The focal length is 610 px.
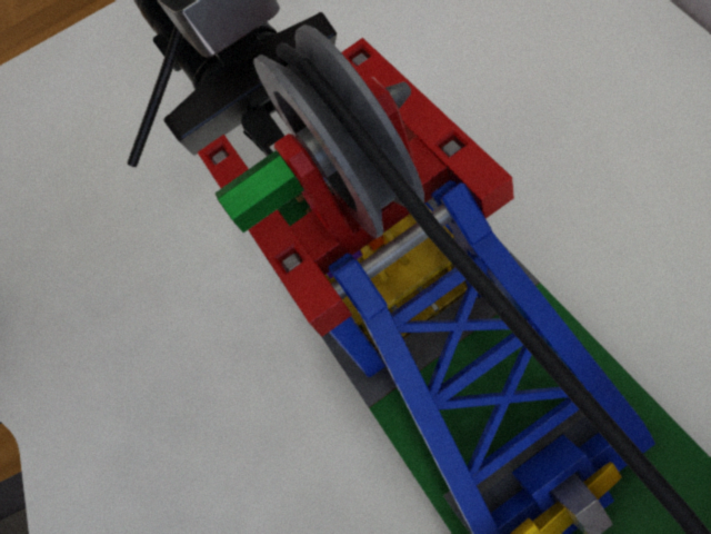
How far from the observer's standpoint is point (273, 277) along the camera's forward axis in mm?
438

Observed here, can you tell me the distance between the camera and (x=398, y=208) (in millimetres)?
228

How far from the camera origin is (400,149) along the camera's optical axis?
169 mm

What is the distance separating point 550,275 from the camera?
382 millimetres

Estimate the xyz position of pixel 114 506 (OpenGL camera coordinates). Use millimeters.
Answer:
(-155, -154, -392)

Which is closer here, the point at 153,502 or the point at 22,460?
the point at 153,502

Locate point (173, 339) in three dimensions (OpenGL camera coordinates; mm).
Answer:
(-131, -52, -437)

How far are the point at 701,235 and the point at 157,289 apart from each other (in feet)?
1.23

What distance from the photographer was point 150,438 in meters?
0.41

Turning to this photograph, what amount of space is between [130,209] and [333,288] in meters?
0.35

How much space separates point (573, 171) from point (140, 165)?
1.164 feet

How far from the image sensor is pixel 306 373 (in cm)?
39.8

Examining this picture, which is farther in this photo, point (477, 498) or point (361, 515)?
point (361, 515)

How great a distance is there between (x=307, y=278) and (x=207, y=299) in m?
0.24

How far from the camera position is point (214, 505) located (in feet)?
1.23

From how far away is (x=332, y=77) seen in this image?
16.9 centimetres

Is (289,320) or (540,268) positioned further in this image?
(289,320)
